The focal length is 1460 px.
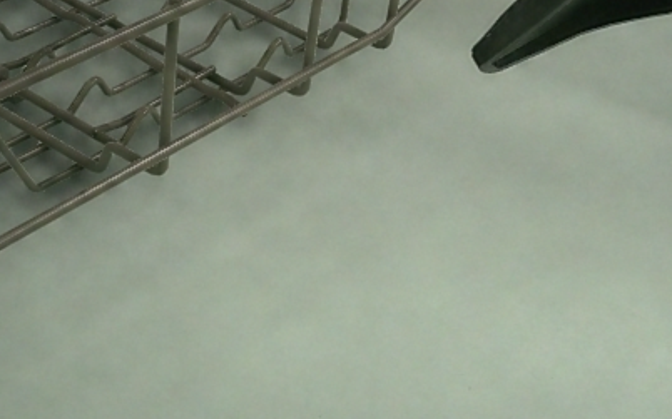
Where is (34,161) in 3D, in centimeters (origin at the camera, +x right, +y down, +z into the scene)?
(-11.6, -1.9, 56.9)

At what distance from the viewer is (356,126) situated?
618 millimetres

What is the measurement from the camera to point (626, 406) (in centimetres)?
49.5

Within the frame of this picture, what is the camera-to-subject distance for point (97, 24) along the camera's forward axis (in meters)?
0.638

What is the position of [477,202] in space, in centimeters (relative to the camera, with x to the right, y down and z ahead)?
(5.6, -0.3, 58.3)

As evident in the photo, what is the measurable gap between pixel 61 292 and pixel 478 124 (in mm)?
210

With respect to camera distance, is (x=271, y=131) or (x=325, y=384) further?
(x=271, y=131)

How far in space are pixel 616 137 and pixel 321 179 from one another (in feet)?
0.461

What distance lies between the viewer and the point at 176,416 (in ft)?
1.530

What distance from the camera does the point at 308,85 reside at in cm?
58.8

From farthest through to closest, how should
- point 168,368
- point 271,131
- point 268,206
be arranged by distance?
1. point 271,131
2. point 268,206
3. point 168,368

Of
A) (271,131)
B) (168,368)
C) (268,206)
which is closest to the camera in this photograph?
(168,368)

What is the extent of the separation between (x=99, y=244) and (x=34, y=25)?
149 millimetres

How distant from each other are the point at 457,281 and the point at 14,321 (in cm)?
15.9

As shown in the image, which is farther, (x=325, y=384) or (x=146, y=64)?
(x=146, y=64)

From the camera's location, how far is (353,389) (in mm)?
486

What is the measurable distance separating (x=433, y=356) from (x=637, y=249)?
0.113m

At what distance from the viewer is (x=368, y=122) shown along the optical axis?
2.039 feet

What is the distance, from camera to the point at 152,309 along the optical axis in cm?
50.7

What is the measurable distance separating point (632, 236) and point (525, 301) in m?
0.068

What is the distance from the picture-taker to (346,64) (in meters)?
0.659

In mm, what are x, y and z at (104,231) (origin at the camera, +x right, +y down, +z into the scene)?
(-84, 8, 539)

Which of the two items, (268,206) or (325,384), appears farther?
(268,206)
